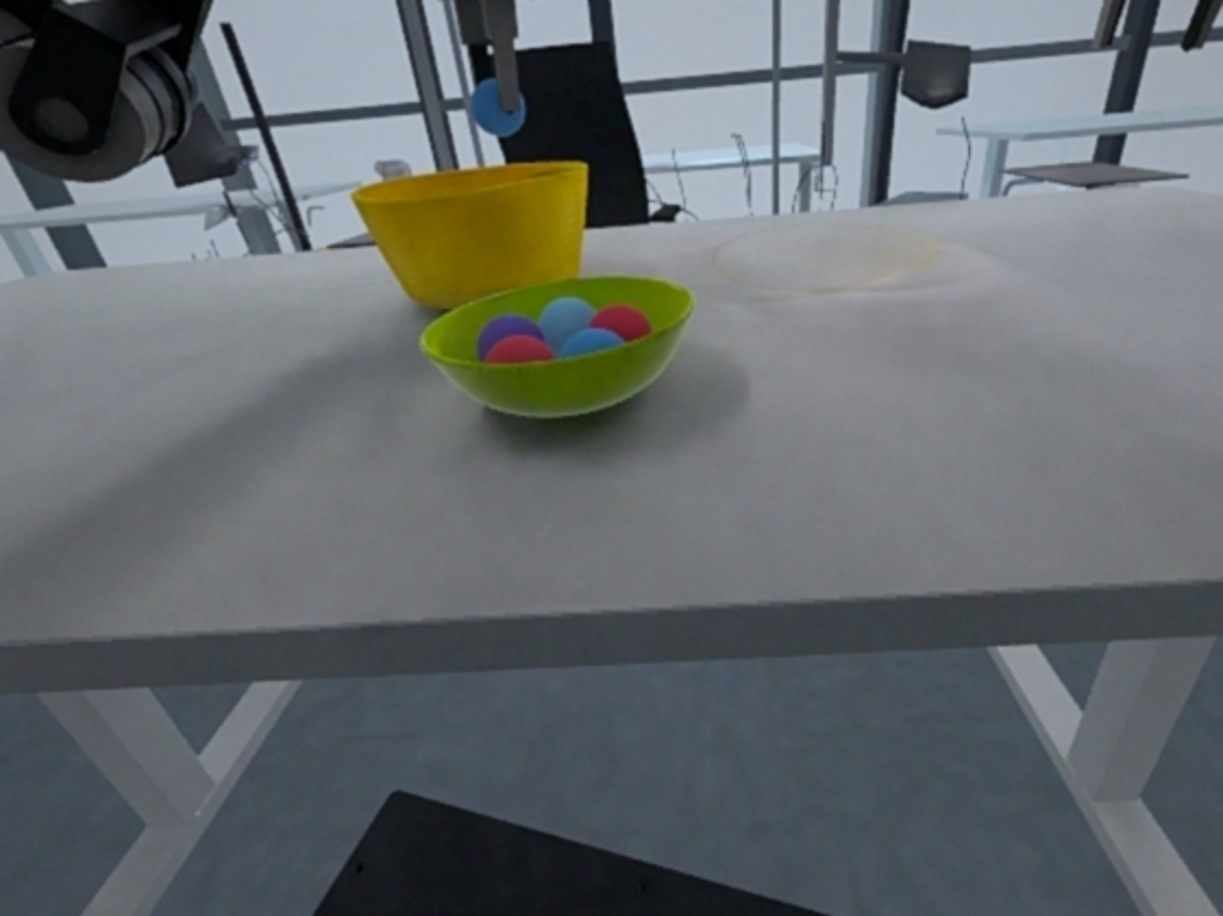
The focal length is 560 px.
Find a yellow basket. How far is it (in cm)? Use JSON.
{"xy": [425, 249], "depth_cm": 44.9}
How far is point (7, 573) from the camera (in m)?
0.22
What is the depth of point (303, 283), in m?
0.64
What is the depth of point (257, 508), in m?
0.25
